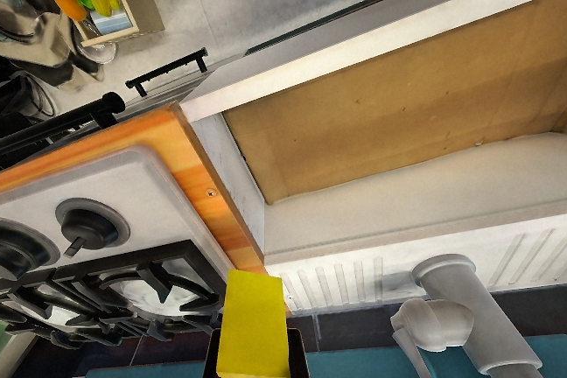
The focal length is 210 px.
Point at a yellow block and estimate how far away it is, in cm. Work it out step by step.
Pixel: (251, 297)
Opposite edges: (222, 323), (285, 323)
Size in pixels = 285 - 222 = 63 px
True size: about 2.8 cm
Depth = focal length * true size / size in pixels = 210 * 2.8 / 63 = 9.3 cm
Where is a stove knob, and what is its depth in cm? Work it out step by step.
Pixel: (98, 229)
Opposite edges: (79, 209), (92, 250)
Size in pixels = sqrt((92 - 79)^2 + (250 - 209)^2) = 43 px
True size: about 3.1 cm
Depth = focal length * true size / size in pixels = 210 * 3.1 / 43 = 15.1 cm
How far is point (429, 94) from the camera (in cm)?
19.2
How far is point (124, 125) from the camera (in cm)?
12.4
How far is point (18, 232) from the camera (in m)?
0.16
